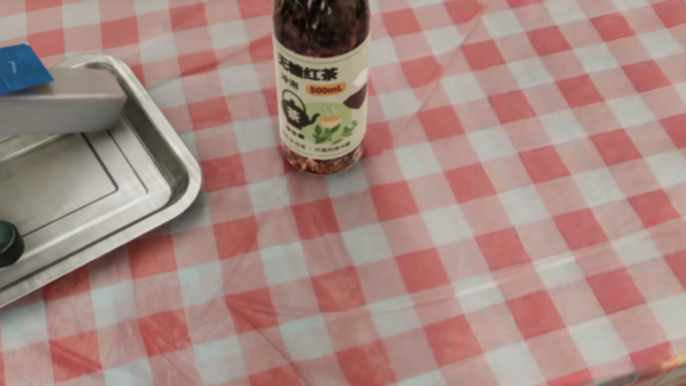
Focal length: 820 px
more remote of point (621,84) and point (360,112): point (621,84)
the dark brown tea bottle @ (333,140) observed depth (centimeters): 58.6
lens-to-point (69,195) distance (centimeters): 60.7
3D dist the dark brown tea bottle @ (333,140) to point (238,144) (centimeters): 9.4
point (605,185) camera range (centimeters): 62.1
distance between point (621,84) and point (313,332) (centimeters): 33.8
